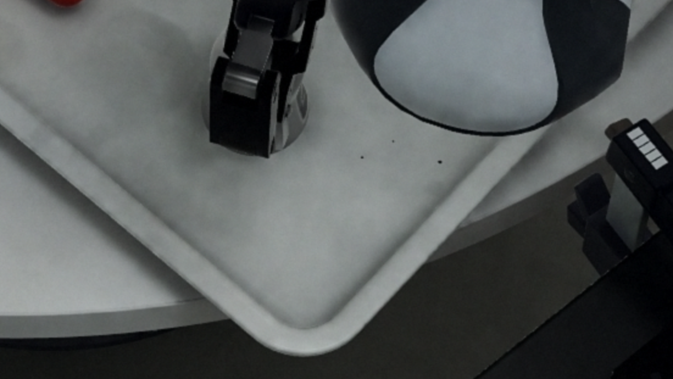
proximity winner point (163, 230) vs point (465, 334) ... point (163, 230)
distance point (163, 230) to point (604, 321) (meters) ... 0.2
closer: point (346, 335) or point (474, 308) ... point (346, 335)
